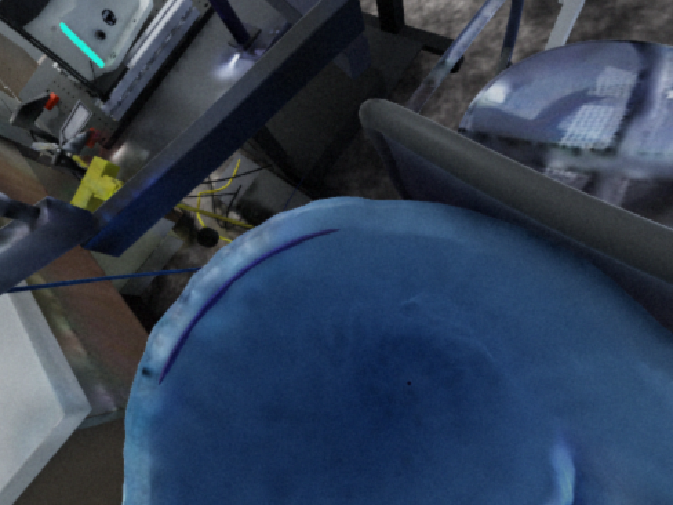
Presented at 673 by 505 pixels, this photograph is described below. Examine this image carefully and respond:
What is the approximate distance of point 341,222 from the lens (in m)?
0.306

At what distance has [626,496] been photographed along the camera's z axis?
0.257 meters

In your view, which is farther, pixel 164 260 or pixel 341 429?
pixel 164 260

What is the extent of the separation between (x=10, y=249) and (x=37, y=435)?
0.245m

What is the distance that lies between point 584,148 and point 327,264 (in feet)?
1.886

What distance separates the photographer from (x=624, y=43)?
592 millimetres

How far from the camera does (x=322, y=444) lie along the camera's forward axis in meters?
0.600

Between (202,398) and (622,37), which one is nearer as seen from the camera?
(202,398)

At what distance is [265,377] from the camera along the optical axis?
46.4 centimetres

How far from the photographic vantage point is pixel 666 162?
1.759 feet

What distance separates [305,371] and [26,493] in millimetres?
391

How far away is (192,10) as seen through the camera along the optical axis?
1.960ft

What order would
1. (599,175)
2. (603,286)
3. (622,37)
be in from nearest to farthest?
(603,286) → (599,175) → (622,37)

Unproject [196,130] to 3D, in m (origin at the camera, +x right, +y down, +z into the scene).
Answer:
(-0.097, -0.084, 0.210)

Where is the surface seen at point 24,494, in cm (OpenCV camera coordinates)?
(-36.3, 28.2, 34.1)

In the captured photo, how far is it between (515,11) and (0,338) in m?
0.976

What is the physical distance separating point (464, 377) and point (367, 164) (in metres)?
0.861

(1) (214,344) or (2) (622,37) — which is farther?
(2) (622,37)

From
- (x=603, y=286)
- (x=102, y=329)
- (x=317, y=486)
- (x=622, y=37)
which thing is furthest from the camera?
(x=622, y=37)

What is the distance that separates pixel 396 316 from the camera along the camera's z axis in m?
0.668

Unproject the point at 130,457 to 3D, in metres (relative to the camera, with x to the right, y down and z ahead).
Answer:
(-0.209, 0.208, 0.299)

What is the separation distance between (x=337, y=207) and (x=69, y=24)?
604 mm

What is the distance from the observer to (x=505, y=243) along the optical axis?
0.256m
